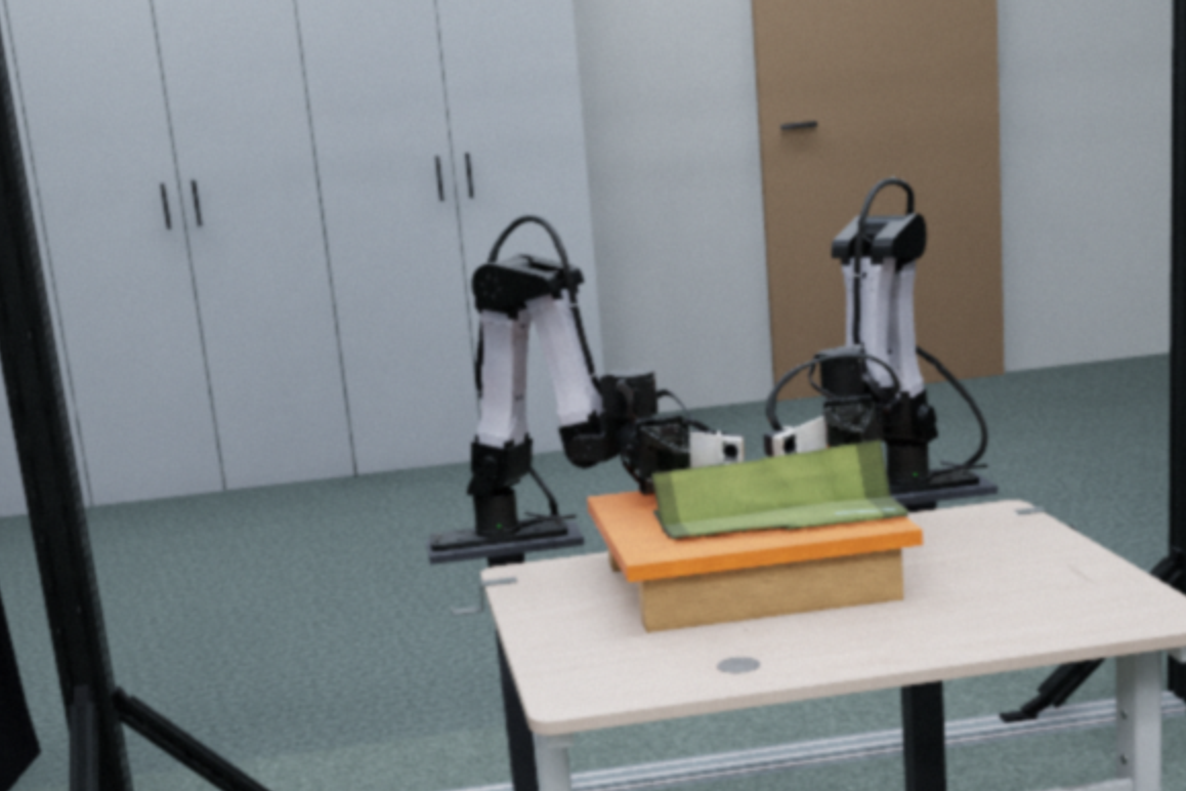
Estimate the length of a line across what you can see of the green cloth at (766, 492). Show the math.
Real size ~ 29.6 cm
Opposite edges: (657, 505), (886, 479)
Size in pixels = sqrt((886 - 657)**2 + (505 - 479)**2) = 230 px
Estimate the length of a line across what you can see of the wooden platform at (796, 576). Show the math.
Real size ~ 36.1 cm
Opposite edges: (608, 559), (903, 586)
Size in pixels = sqrt((903 - 608)**2 + (586 - 559)**2) = 296 px
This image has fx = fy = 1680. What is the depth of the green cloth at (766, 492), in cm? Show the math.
Depth = focal length * real size / size in pixels = 1680 * 29.6 / 230 = 216.2 cm
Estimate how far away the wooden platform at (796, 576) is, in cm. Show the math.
Depth = focal length * real size / size in pixels = 1680 * 36.1 / 296 = 204.9 cm
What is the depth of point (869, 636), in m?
1.939
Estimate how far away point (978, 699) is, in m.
3.393
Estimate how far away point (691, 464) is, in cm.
221.8
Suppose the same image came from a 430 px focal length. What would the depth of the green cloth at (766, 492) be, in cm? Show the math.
Depth = focal length * real size / size in pixels = 430 * 29.6 / 230 = 55.3 cm
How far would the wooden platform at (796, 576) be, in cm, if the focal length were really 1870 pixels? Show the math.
Depth = focal length * real size / size in pixels = 1870 * 36.1 / 296 = 228.1 cm
